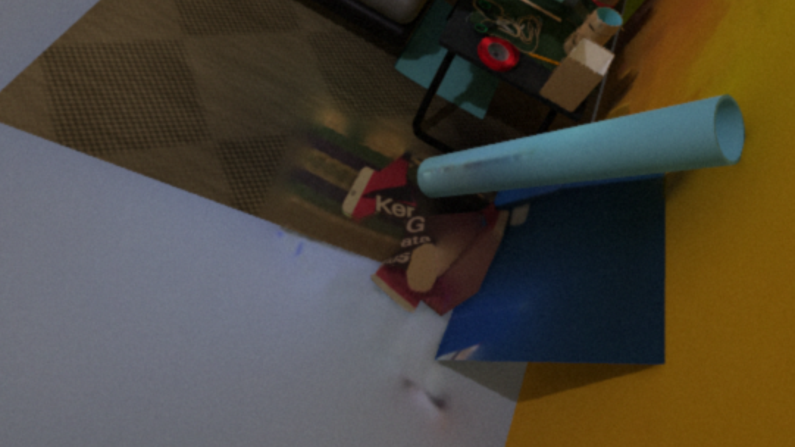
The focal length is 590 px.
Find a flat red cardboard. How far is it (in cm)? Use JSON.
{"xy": [371, 196], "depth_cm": 135.0}
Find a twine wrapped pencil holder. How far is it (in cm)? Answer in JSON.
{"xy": [595, 21], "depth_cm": 136.7}
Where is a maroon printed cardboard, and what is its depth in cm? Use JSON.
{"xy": [453, 247], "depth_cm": 132.1}
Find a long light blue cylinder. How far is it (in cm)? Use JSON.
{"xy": [685, 125], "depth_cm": 88.3}
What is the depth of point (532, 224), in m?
1.29
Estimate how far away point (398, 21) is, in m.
1.48
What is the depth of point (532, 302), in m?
1.11
